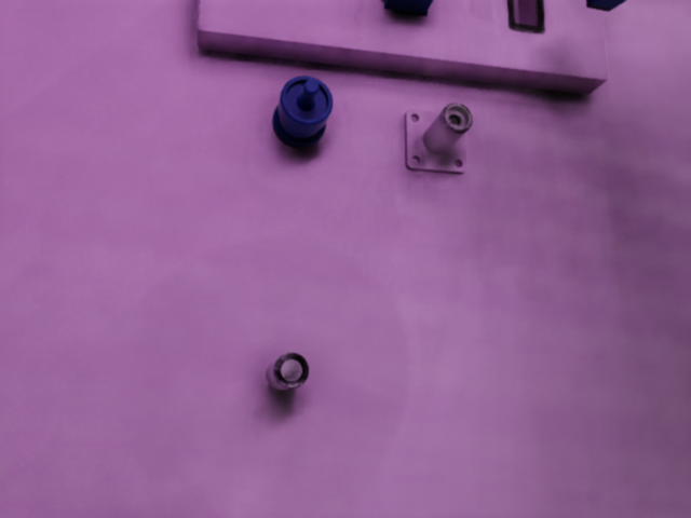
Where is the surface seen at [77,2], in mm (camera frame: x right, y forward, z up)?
(-69, 164, 66)

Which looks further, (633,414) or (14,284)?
(633,414)

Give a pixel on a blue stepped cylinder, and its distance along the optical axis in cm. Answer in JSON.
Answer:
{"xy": [299, 131], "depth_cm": 15.8}

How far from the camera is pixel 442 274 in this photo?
0.169m

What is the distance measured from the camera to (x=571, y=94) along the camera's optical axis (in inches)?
7.52

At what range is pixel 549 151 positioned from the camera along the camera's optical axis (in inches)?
7.28

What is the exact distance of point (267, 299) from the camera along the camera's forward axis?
6.21 inches

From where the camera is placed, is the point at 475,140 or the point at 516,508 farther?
the point at 475,140

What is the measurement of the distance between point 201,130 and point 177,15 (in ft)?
0.108

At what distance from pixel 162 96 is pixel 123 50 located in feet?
0.052

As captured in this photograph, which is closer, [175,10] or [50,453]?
[50,453]

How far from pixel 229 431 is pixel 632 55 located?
0.165 m

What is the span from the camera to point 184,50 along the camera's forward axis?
0.167m

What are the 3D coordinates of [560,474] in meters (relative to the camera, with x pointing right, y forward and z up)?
(0.056, 0.164, -0.056)

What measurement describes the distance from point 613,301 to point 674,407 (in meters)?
0.033

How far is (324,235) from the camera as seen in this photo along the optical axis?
16.5cm

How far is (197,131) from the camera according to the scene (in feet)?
0.536

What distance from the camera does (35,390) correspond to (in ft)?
0.466
